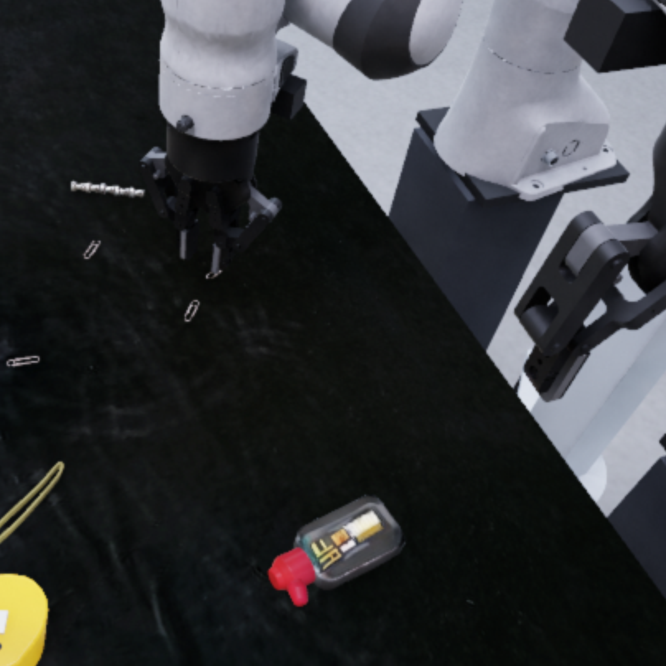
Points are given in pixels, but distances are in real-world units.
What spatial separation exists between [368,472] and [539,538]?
0.493ft

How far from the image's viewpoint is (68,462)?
67.8 cm

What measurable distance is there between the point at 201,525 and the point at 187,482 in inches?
1.62

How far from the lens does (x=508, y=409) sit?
0.796 m

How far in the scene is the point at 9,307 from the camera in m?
0.773

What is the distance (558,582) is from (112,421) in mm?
390

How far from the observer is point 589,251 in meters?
0.334

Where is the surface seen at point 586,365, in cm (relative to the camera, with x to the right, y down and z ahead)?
(30.1, 4.0, 104.1)

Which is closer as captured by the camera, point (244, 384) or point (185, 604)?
point (185, 604)

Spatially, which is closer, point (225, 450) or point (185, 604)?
point (185, 604)

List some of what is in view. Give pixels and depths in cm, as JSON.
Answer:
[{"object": "bottle", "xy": [358, 543], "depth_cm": 64.3}]

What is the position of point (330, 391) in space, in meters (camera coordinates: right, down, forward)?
(-0.003, 0.054, 0.774)

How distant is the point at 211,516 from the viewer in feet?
2.196

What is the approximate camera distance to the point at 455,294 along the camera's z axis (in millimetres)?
1130

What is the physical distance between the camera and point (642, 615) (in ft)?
2.237

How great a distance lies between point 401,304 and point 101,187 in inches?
13.38

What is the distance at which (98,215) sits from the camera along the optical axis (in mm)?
873

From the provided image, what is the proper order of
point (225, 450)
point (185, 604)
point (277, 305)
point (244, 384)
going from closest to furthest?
point (185, 604) < point (225, 450) < point (244, 384) < point (277, 305)
